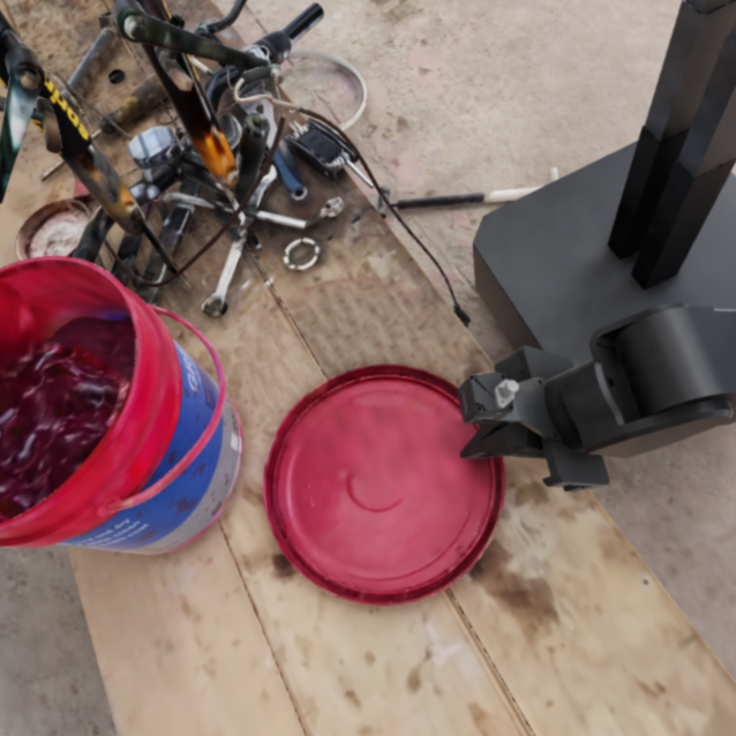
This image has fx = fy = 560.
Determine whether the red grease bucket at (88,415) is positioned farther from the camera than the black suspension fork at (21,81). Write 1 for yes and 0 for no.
1

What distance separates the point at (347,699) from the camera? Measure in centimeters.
42.6

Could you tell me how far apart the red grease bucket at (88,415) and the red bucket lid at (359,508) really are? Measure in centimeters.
23.5

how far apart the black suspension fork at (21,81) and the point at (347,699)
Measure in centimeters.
49.7

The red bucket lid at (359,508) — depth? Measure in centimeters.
48.1

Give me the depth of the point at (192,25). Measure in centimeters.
82.9

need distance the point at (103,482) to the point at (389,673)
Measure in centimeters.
25.9

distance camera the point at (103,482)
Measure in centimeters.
35.4

